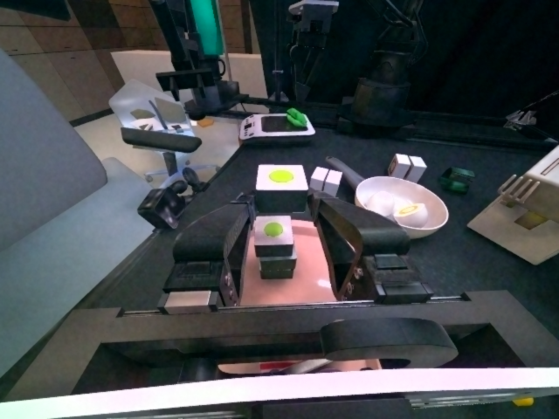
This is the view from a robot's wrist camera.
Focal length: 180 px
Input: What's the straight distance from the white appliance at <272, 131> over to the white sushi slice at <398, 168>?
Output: 278 mm.
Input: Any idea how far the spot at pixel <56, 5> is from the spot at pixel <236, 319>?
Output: 244 mm.
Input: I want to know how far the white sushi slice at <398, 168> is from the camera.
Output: 339 mm.
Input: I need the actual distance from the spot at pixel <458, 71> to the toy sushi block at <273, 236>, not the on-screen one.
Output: 744 mm.
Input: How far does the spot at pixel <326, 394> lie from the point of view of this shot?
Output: 32 mm.
